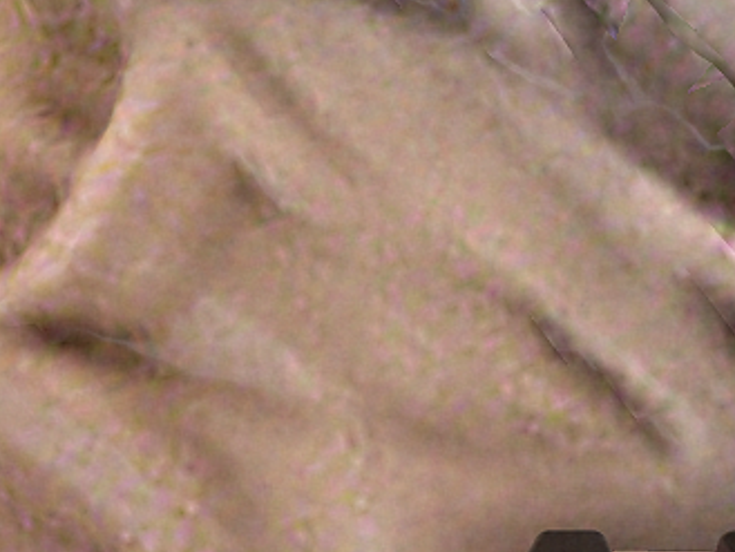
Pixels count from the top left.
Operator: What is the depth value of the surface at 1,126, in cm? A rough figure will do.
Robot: 10 centimeters.
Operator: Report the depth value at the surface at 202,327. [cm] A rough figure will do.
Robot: 9 centimeters.
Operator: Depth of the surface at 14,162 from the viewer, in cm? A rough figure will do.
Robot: 10 centimeters.
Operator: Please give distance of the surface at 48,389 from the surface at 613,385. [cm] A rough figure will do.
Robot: 4 centimeters.
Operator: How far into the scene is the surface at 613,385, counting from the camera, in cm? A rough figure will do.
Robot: 9 centimeters.
